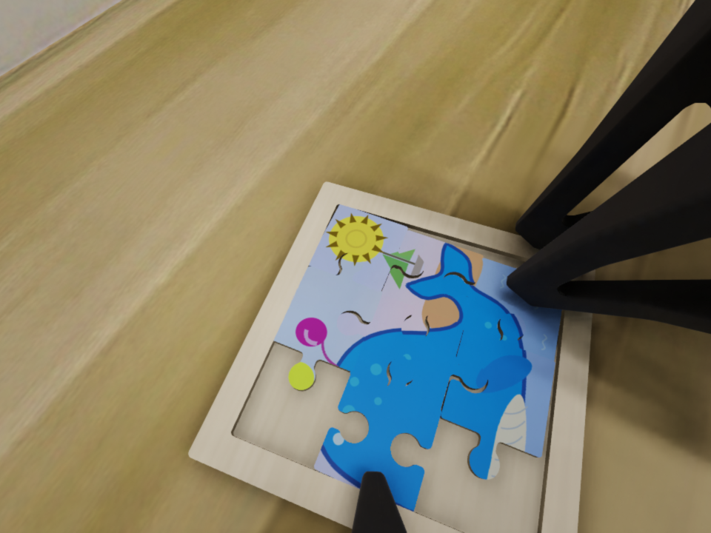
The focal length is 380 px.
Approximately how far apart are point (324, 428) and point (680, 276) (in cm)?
14.2

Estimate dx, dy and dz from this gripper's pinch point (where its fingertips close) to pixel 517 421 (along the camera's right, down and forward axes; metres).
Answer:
(0.044, -0.010, 0.018)

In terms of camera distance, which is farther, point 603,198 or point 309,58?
point 309,58

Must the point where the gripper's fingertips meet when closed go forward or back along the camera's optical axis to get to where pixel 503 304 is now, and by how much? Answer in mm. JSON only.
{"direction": "forward", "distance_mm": 35}

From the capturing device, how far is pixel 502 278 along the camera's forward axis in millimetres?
137

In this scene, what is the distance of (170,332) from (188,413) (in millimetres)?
29

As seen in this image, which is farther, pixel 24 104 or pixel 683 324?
pixel 24 104

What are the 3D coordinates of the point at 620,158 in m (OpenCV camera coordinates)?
(0.075, -0.031, 0.107)

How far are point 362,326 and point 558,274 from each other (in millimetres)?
62

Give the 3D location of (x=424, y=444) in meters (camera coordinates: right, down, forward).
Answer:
(0.020, 0.053, 0.111)

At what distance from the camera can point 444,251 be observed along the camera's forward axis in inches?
5.59

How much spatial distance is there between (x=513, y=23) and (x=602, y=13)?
0.054 m

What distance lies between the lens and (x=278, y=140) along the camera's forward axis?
0.578ft

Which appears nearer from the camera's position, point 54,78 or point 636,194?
point 636,194

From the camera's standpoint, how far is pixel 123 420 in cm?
11.9

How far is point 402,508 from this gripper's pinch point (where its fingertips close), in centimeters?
1.5

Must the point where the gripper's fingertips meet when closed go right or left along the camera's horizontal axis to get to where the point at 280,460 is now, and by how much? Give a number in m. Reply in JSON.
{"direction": "left", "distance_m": 0.026}

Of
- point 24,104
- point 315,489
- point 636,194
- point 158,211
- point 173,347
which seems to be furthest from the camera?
point 24,104

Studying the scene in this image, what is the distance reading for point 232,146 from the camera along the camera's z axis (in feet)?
0.571

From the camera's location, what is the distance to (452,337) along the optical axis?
0.415 feet

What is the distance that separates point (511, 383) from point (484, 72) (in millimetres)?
160

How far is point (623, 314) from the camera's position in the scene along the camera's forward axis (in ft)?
0.359

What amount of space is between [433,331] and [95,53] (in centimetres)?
23.5

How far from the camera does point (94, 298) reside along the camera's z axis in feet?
0.455

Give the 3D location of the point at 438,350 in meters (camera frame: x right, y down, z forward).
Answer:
(0.028, 0.028, 0.124)

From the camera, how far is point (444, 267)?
5.46 inches

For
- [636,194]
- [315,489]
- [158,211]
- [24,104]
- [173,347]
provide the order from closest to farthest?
1. [636,194]
2. [315,489]
3. [173,347]
4. [158,211]
5. [24,104]
